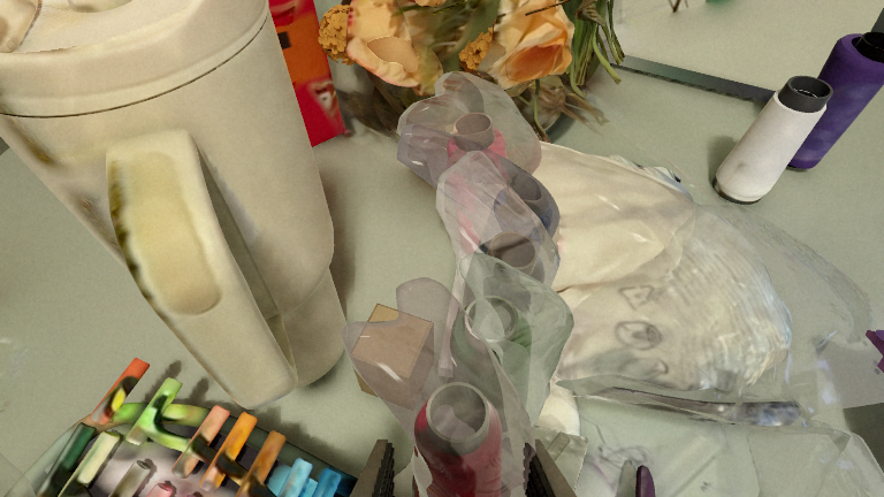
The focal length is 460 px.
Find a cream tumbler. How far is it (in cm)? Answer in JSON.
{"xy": [215, 191], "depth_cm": 17.5}
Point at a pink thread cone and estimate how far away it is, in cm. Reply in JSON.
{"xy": [474, 116], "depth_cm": 29.7}
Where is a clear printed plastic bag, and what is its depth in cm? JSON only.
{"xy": [755, 350], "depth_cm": 33.0}
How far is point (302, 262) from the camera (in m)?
0.241
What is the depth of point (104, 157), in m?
0.150
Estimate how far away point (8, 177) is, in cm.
48.3
